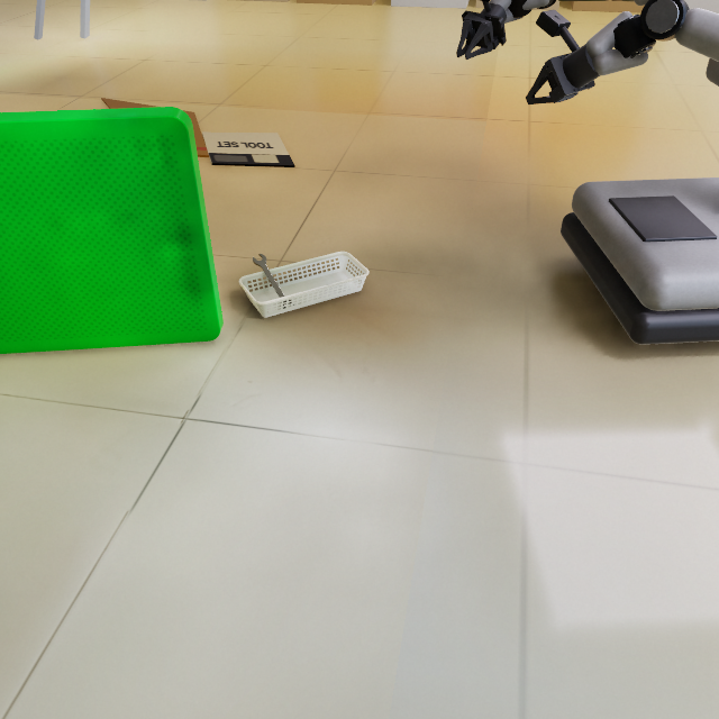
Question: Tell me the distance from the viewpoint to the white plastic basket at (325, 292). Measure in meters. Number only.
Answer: 1.61

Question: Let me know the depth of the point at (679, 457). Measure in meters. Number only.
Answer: 1.18

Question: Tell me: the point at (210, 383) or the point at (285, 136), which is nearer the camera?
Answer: point at (210, 383)

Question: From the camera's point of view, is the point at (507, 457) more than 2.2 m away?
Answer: No

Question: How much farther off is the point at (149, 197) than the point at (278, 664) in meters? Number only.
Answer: 0.35

